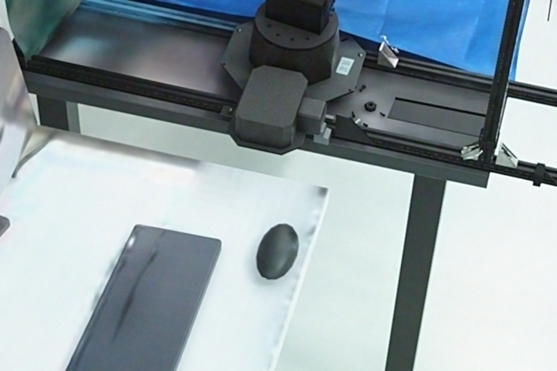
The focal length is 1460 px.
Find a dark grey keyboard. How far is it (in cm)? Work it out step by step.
Pixel: (136, 307)
Edges: (103, 290), (193, 324)
Span in pixels = sqrt((193 - 103)^2 + (324 - 290)^2) = 96 px
Physical span: about 13.0 cm
Distance = focal length * physical span / span in pixels = 1460 * 13.0 / 96 = 197.7 cm
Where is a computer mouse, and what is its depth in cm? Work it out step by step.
Pixel: (282, 245)
Edges: (259, 243), (295, 260)
Span in pixels = sqrt((295 - 259)^2 + (260 - 243)^2) = 40 px
Physical span: about 5.4 cm
Distance = focal length * physical span / span in pixels = 1460 * 5.4 / 40 = 197.1 cm
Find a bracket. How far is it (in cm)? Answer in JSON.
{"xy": [388, 56], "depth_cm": 220.3}
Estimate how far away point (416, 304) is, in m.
2.41
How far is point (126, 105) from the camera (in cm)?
217.8
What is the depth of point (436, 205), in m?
2.22
